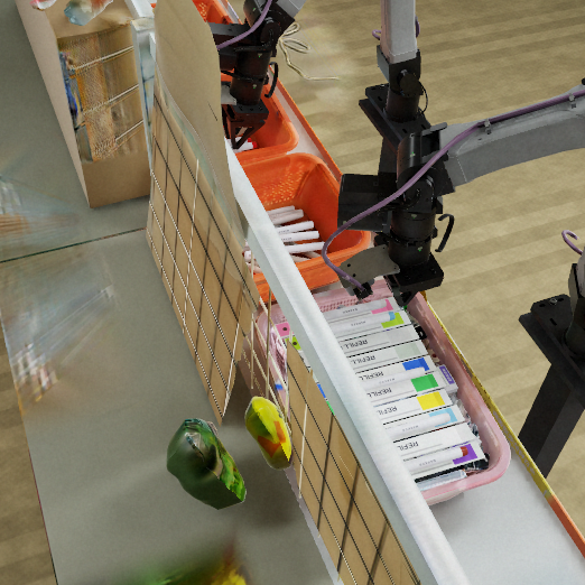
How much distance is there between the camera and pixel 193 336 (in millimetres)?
1177

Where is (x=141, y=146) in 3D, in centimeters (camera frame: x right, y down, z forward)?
(-25.3, -24.6, 135.7)

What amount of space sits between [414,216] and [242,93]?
535mm

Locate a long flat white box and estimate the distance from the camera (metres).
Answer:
[374,358], 1.101 metres

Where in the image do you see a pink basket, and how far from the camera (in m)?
(467, 396), 1.061 m

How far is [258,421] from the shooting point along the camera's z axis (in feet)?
3.181

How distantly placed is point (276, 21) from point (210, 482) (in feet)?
2.490

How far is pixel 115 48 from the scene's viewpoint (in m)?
1.214

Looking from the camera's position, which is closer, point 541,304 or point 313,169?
point 541,304

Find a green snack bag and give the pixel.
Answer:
[186, 461]

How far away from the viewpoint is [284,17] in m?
1.320

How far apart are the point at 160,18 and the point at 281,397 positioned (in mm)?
492

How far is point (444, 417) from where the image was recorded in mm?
1023

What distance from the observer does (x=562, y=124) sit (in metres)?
0.891

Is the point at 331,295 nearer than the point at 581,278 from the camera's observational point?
No

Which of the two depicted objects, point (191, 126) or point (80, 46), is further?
point (80, 46)

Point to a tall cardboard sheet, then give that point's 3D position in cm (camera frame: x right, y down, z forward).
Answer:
(188, 192), at (-13.7, -13.3, 106.7)

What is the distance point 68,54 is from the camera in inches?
47.02

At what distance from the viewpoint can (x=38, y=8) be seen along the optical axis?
1159 millimetres

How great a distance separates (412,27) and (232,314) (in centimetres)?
71.5

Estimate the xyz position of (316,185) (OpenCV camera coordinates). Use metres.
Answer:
(0.042, -0.184, 1.378)

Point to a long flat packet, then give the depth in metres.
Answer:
[355, 345], 1.115 metres
